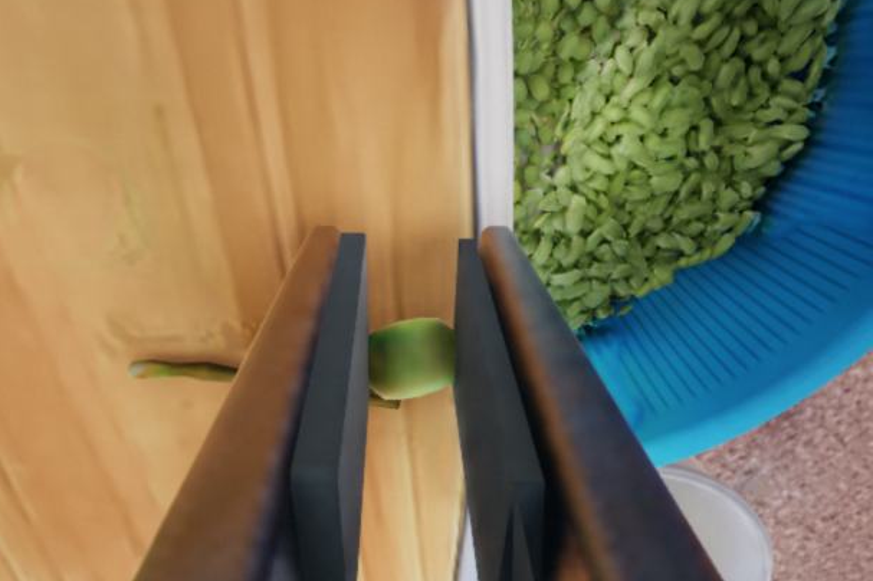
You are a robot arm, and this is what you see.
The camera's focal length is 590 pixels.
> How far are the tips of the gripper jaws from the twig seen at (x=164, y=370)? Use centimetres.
About 4 centimetres from the twig seen at (x=164, y=370).
